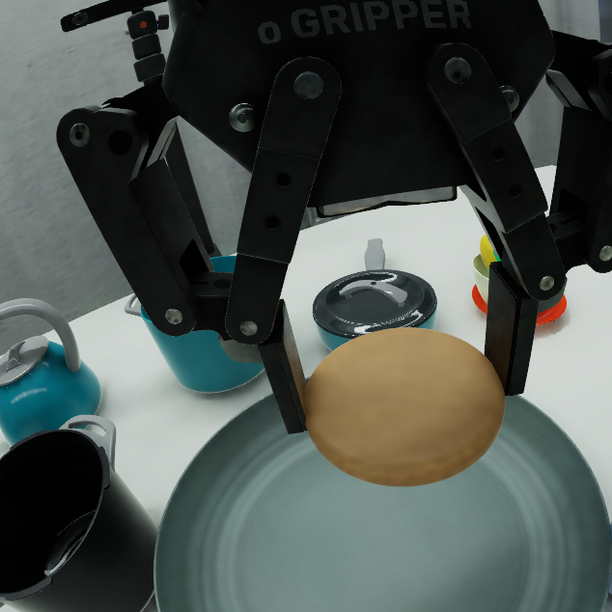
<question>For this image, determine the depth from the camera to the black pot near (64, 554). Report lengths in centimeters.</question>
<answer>23.3</answer>
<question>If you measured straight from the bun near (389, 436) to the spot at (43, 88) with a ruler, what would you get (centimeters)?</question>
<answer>101.6</answer>
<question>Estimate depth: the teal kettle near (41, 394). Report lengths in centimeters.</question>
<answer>31.7</answer>
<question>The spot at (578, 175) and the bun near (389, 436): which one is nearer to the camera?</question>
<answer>spot at (578, 175)</answer>
